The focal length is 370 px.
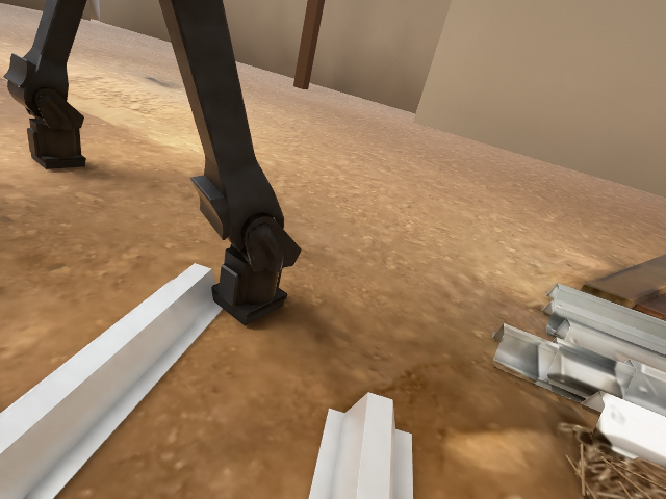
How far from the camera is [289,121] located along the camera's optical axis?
5.153ft

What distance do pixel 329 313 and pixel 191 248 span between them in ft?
0.708

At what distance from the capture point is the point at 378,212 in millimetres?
828

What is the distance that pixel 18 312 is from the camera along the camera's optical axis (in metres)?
0.354

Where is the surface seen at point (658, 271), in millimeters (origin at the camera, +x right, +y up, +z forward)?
(734, -51, 844)

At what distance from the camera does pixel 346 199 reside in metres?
0.858

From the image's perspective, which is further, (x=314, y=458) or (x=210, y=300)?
(x=210, y=300)

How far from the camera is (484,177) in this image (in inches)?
57.83

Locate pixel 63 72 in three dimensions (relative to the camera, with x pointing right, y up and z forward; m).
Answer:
(-0.428, 0.283, 0.595)

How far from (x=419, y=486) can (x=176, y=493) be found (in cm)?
18.0

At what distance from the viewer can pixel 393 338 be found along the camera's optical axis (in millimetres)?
449

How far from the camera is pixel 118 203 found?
0.589 m

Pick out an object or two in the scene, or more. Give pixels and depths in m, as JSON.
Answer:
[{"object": "silver metal strip", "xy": [638, 429], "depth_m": 0.365}]

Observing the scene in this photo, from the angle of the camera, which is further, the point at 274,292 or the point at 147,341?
the point at 274,292

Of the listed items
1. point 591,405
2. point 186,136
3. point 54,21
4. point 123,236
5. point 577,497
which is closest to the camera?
point 577,497

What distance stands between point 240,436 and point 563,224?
1.137 m

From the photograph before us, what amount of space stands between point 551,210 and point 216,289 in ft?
3.884

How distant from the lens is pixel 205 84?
28.1 centimetres
